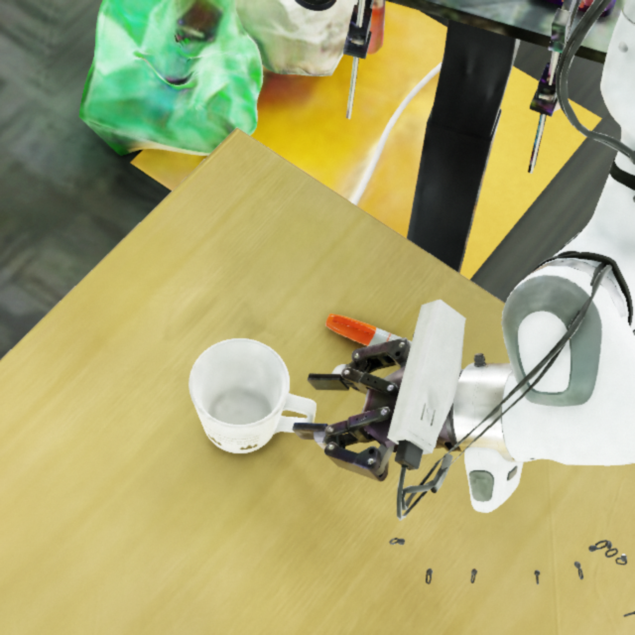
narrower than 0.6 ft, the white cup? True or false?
True.
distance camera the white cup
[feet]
Approximately 4.5 ft.
